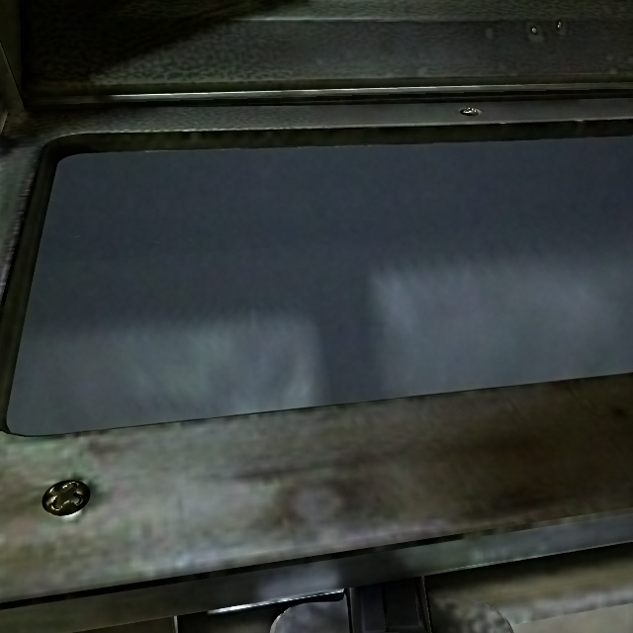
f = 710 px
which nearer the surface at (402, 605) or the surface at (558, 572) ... surface at (402, 605)
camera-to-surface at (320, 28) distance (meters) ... 0.264
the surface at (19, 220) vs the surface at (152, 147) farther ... surface at (152, 147)
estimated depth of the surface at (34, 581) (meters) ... 0.093
